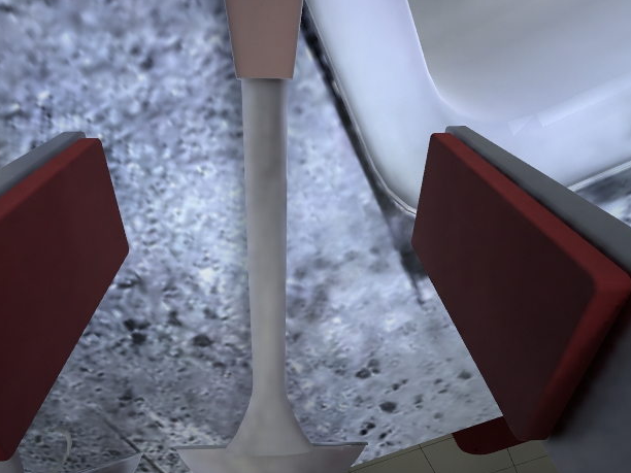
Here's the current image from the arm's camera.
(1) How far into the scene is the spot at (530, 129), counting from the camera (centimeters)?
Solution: ~15.4 cm.
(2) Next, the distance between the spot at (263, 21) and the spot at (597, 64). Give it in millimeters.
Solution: ~146 mm.
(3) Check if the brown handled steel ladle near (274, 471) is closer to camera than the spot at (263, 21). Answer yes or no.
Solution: No.
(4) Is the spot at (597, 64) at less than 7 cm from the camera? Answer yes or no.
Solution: No.
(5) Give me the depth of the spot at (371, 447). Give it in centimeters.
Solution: ~23.1 cm.
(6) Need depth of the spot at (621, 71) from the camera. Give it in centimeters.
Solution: ~15.6 cm.
